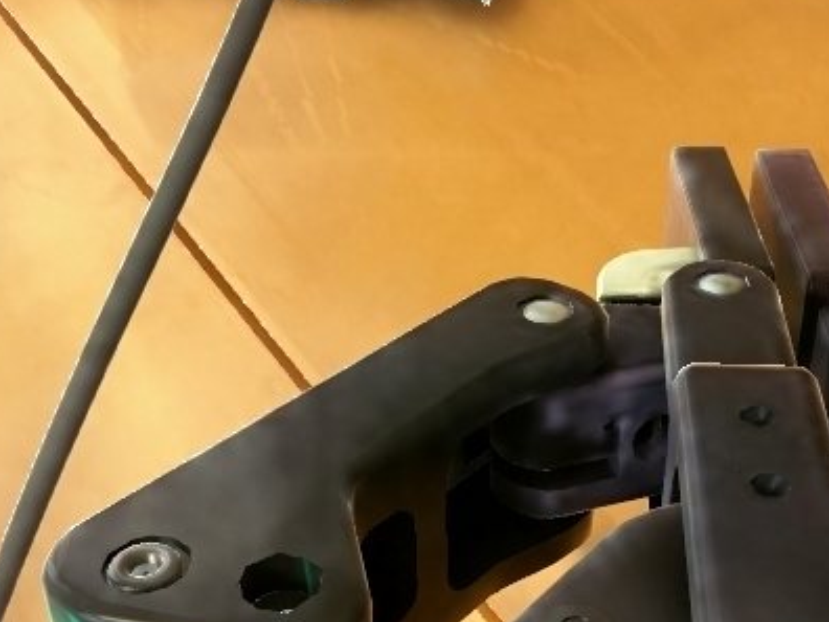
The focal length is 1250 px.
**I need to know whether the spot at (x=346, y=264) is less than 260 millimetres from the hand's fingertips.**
Yes.

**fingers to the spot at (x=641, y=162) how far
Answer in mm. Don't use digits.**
One hundred twenty-three millimetres.

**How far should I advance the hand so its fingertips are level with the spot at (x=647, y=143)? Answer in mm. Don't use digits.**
One hundred twenty-two millimetres.

